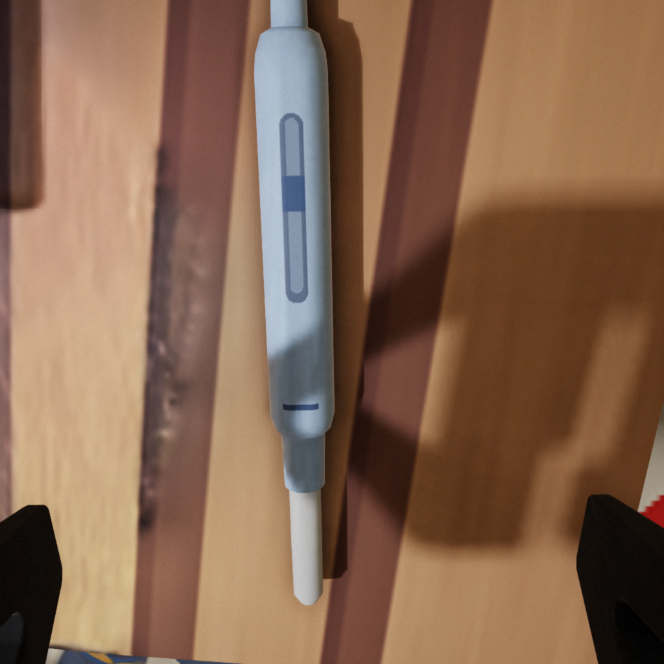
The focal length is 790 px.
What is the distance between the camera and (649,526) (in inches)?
3.89

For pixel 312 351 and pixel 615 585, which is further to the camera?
pixel 312 351

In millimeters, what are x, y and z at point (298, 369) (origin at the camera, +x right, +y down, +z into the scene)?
(-6, 7, 140)

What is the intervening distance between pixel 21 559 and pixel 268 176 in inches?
2.71

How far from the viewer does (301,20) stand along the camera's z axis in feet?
0.412

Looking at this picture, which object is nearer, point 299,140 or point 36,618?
point 36,618

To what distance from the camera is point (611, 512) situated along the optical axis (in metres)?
0.104

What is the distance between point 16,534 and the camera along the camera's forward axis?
100 millimetres

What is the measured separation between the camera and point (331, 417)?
0.482 feet

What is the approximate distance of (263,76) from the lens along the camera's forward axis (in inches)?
4.96

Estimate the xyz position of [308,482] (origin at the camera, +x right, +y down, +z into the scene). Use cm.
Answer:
(-0.4, 2.9, 14.9)

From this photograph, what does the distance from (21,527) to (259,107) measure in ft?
0.240

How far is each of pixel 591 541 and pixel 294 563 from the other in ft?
0.216

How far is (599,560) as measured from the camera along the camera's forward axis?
108mm

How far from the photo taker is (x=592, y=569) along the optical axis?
4.38 inches

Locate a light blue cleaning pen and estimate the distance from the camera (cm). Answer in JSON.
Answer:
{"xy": [308, 412], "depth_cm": 14.3}

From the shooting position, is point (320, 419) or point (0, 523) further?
point (320, 419)

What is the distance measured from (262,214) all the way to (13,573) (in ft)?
0.223
